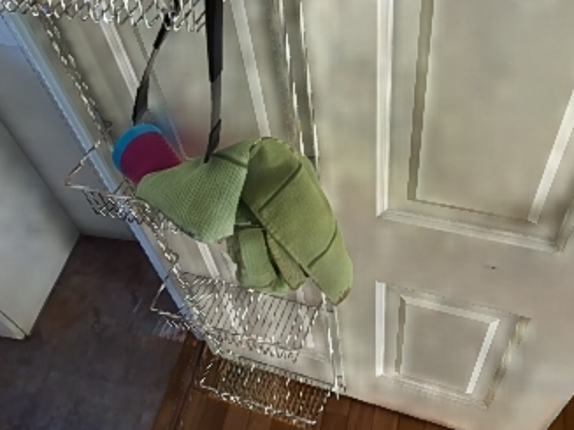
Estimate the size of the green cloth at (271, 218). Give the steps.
Real span ≈ 23.3 cm
Opposite edges: (196, 157), (351, 284)
Span in pixels = √((351 − 196)² + (284 − 157)²) = 200 px
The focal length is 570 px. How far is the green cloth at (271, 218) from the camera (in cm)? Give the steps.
Distance from the camera = focal length × real span ÷ span in pixels = 570 × 23.3 ÷ 200 = 66.4 cm
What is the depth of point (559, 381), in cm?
92.2
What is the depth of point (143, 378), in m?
1.494
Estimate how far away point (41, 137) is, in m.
1.450
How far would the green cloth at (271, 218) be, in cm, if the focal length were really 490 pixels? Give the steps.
Distance from the camera = focal length × real span ÷ span in pixels = 490 × 23.3 ÷ 200 = 57.1 cm
